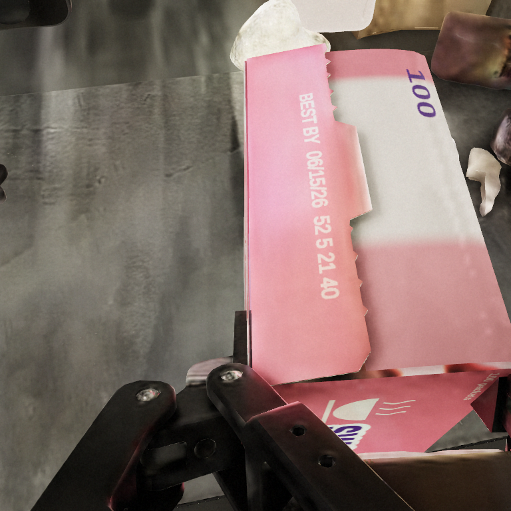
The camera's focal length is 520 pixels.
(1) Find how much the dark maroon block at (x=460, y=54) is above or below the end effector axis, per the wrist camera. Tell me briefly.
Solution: 0.111 m up in the wrist view.
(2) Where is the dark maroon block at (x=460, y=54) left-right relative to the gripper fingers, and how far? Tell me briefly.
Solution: Should be 0.169 m right.
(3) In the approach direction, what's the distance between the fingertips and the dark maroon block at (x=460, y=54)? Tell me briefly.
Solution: About 0.356 m.
